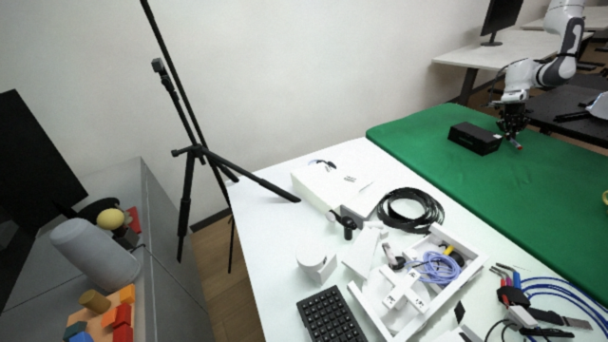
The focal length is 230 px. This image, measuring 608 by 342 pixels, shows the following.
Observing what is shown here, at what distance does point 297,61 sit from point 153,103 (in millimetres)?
986

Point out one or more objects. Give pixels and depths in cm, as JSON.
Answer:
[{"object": "white tray", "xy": [462, 256], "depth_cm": 73.0}]

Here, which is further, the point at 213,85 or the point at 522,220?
the point at 213,85

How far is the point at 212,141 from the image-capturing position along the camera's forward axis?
64.19 inches

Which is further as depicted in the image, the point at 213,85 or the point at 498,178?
the point at 213,85

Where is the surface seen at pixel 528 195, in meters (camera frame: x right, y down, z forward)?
(0.861, 0.093, 0.883)

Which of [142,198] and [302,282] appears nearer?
[302,282]

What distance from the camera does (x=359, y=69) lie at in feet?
6.603

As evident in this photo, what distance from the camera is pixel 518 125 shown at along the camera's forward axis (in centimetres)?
107.7

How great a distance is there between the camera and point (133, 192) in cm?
113.5

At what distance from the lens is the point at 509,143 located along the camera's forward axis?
1145 mm

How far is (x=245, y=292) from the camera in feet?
4.796

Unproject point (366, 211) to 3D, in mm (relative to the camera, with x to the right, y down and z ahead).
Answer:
(232, 151, 860)

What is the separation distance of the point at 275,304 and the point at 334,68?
1.739 metres

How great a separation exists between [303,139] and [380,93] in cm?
93.5

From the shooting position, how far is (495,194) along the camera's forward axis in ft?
2.975

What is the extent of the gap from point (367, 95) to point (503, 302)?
1920mm

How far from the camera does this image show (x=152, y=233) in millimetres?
1016
